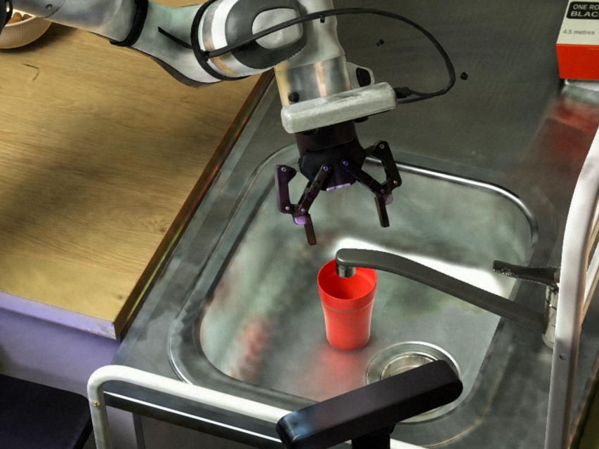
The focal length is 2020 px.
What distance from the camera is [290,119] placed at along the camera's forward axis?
2352mm

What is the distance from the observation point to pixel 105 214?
251.5 cm

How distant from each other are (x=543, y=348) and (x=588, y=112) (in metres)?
0.411

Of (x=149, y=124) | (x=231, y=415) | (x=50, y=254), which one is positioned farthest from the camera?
(x=149, y=124)

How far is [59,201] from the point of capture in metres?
2.534

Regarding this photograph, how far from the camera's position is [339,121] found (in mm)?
2366

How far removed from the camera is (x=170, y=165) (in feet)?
8.441

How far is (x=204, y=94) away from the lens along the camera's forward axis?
2.665 m

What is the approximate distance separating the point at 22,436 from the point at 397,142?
23.88 inches

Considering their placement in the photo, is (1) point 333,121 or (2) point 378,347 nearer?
(1) point 333,121

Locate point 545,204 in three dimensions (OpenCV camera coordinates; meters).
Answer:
(0.304, -0.025, 2.504)

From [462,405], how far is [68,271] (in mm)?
514

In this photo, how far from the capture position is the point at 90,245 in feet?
8.131

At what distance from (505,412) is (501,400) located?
0.018 metres

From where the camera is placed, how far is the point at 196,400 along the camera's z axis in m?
2.247

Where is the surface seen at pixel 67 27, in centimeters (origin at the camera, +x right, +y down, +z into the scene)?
(-32.0, -27.2, 277.4)

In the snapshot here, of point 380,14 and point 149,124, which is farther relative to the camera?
point 149,124
